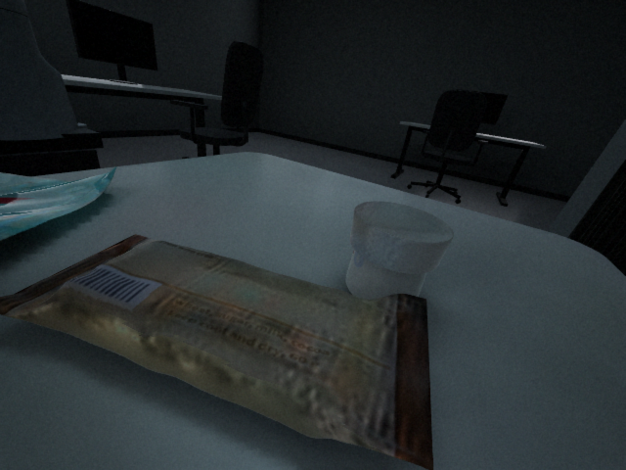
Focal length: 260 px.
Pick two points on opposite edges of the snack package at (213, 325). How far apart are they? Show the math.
Physical span ≈ 18.0 cm
Edge pixels: (43, 279), (430, 385)
Span in pixels = sqrt((430 - 43)^2 + (385 - 279)^2) = 401 px
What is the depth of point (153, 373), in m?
0.111
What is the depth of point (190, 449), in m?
0.090
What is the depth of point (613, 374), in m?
0.146
